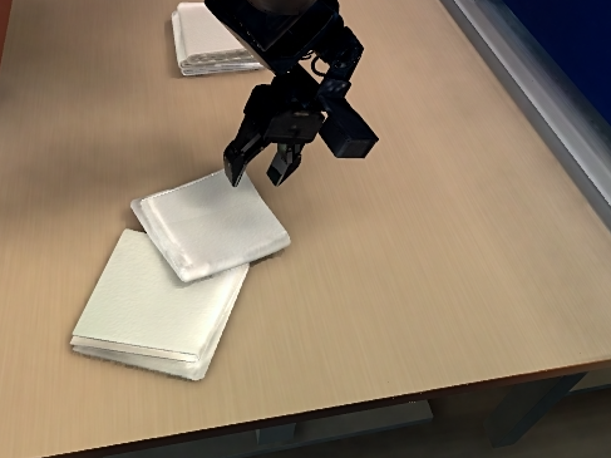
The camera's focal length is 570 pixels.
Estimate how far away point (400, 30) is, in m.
1.145
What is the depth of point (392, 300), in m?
0.725
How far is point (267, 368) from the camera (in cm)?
65.7
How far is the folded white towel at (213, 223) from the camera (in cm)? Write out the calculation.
Actual size: about 15.9 cm
Edge pixels: (154, 244), (265, 205)
Size in the image = sqrt((265 - 154)^2 + (244 - 205)^2) = 118 px
Depth = focal length * actual size / size in the image = 570 * 15.9 / 118 = 76.8 cm
